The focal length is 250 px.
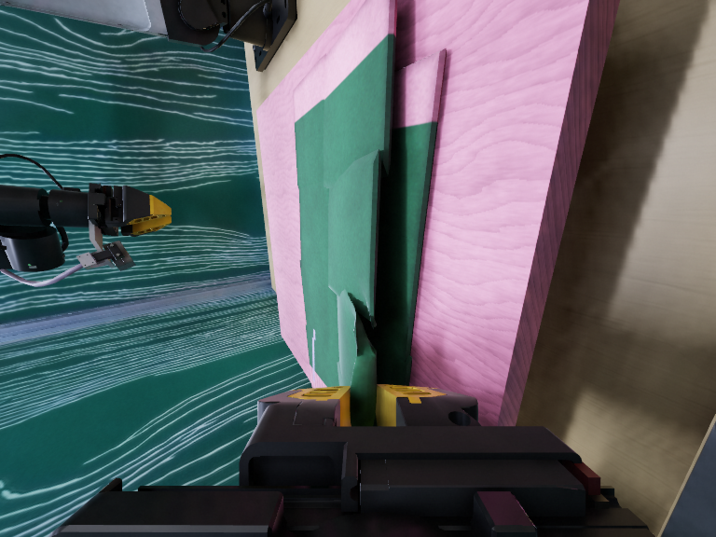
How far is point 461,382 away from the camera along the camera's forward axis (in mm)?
119

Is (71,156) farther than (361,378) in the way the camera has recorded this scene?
Yes

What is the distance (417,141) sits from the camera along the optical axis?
111 mm

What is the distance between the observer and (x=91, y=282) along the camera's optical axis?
590mm

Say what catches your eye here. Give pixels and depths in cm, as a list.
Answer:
- short trousers [356, 112]: 13.2 cm

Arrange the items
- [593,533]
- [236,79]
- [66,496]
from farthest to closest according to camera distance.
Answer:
1. [236,79]
2. [66,496]
3. [593,533]

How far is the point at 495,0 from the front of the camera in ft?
0.27

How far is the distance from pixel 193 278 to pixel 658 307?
0.84 m

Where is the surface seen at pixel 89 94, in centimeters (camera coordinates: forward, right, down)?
(51.8, -55.7, -36.0)

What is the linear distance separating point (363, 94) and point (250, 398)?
0.41m

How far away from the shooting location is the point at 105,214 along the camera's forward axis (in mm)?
390

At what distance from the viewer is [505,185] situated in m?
0.09

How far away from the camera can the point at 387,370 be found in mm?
163

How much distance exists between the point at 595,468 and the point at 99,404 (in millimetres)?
562

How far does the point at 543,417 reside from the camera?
0.518 feet

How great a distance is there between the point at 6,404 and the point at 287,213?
1.668ft

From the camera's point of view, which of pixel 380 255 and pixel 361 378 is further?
pixel 380 255

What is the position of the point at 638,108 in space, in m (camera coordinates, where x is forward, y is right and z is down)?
(0.105, 0.117, -0.067)
